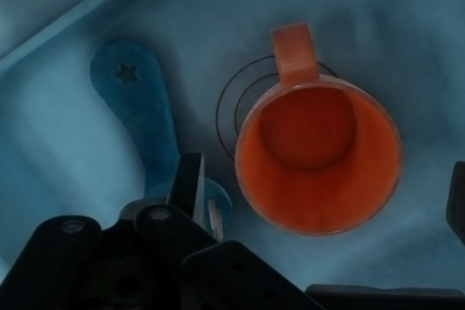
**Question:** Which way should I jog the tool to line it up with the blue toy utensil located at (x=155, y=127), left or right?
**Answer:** left

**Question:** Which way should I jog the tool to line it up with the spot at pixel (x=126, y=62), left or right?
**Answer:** left

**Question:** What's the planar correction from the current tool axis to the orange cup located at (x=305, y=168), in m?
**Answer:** 0.002 m right / 0.021 m down

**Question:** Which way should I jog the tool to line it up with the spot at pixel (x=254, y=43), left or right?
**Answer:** left

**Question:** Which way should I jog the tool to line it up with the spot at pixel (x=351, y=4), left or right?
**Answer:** right

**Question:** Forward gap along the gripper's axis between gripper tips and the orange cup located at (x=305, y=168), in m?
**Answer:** 0.045 m

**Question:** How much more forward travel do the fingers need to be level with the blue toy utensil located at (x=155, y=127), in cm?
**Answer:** 4.2 cm

